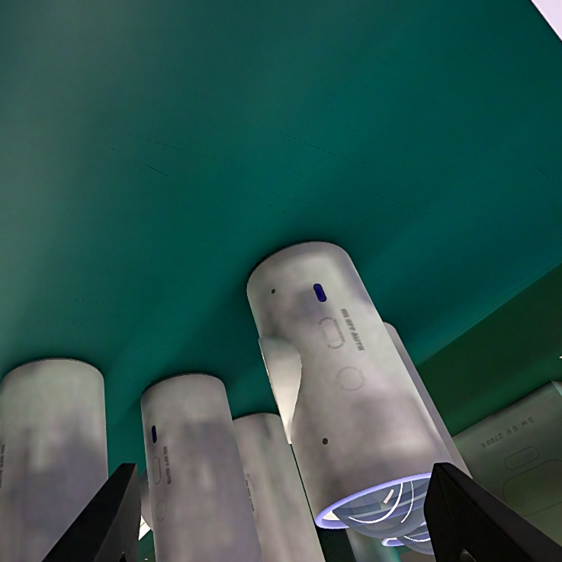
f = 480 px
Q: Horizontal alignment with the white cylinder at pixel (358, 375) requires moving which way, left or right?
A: Right
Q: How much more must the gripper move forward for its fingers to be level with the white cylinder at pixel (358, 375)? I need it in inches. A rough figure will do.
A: About 2 inches
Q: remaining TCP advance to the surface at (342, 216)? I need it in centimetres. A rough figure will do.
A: About 11 centimetres
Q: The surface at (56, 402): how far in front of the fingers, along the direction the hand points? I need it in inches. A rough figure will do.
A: About 4 inches
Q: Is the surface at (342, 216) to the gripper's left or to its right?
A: Right
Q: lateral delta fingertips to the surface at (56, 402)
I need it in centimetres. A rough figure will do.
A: Left by 8 centimetres
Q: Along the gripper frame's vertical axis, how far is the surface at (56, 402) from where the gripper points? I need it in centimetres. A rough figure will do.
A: Down by 6 centimetres
